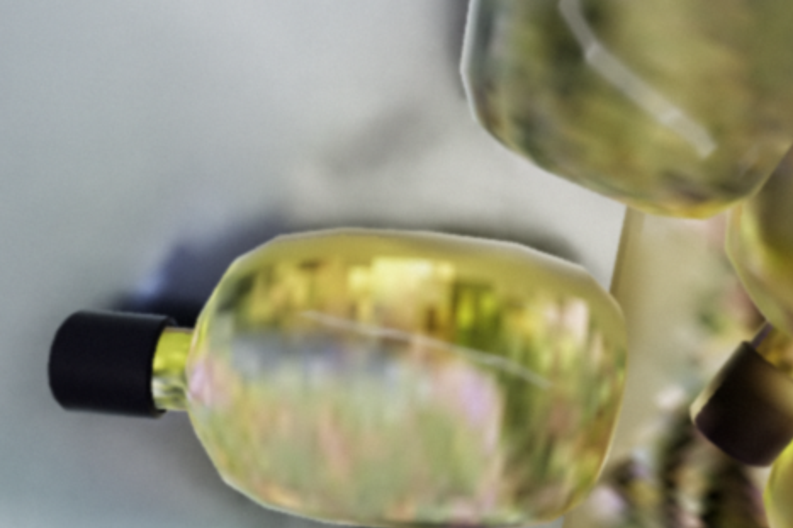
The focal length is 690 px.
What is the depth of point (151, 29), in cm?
9.5
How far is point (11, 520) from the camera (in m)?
0.125
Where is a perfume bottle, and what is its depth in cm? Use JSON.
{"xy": [348, 367], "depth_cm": 8.8}
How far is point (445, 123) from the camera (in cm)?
10.0
